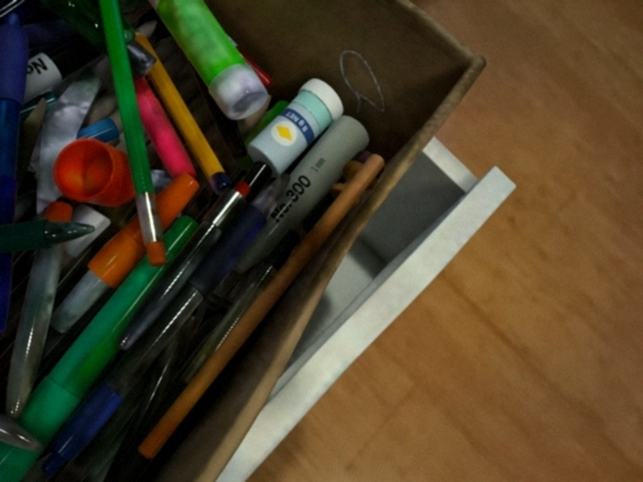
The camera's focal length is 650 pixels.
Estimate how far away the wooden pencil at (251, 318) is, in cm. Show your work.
Physical size ≈ 14.5 cm
Endpoints: (143, 455), (380, 156)
Apparent size = √((380 - 143)² + (455 - 156)²) = 382 px
Depth = focal length · physical size / apparent size = 650 · 14.5 / 382 = 24.7 cm
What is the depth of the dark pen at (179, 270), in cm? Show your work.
Physical size ≈ 7.8 cm
Endpoints: (120, 348), (246, 183)
Apparent size = √((246 - 120)² + (348 - 183)²) = 208 px
Depth = focal length · physical size / apparent size = 650 · 7.8 / 208 = 24.4 cm
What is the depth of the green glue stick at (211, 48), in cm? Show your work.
Physical size ≈ 1.9 cm
Endpoints: (191, 62), (229, 38)
Apparent size = √((229 - 191)² + (62 - 38)²) = 45 px
Depth = focal length · physical size / apparent size = 650 · 1.9 / 45 = 27.4 cm
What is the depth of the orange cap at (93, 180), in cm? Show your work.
Physical size ≈ 2.4 cm
Endpoints: (89, 203), (102, 141)
Apparent size = √((102 - 89)² + (203 - 141)²) = 63 px
Depth = focal length · physical size / apparent size = 650 · 2.4 / 63 = 24.8 cm
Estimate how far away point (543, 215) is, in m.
0.937
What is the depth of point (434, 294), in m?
0.842
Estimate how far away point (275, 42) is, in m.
0.308
